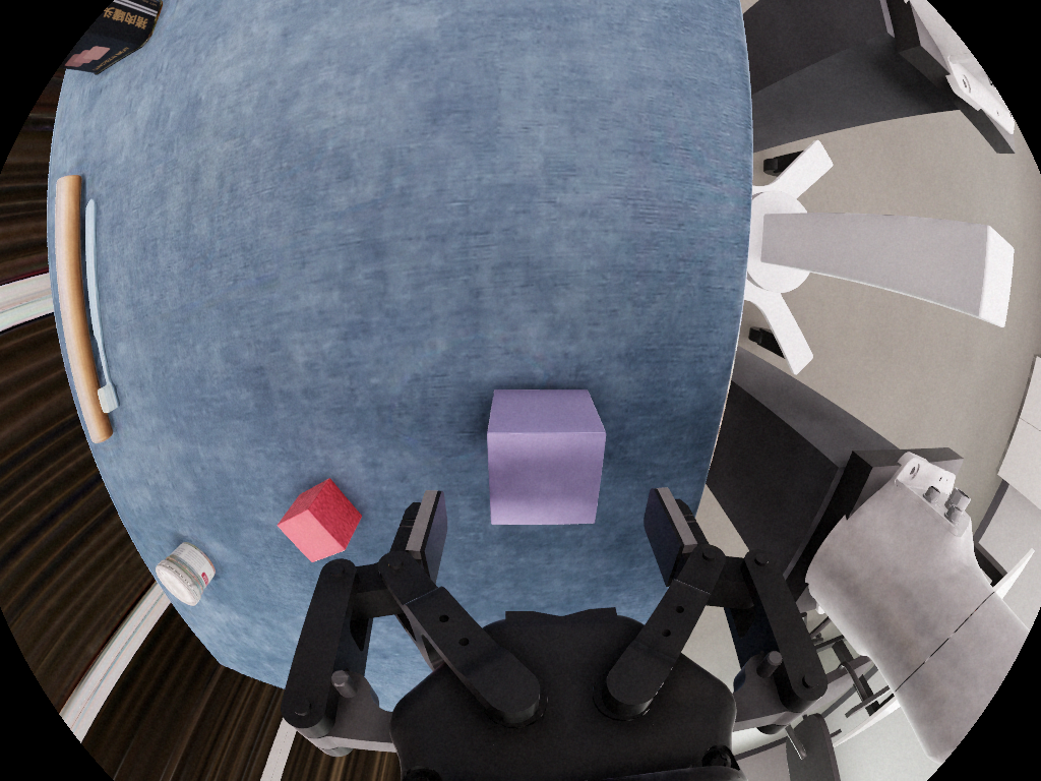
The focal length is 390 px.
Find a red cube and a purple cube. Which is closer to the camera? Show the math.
Red cube: at (312, 530), depth ≈ 20.1 cm
Purple cube: at (527, 436), depth ≈ 15.9 cm
Comparison: 15.9 < 20.1
Closer: purple cube
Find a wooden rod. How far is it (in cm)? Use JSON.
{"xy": [86, 388], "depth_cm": 18.3}
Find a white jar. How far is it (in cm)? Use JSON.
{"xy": [202, 564], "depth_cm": 25.9}
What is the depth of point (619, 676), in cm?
6.7
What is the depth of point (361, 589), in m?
0.103
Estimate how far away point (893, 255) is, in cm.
24.9
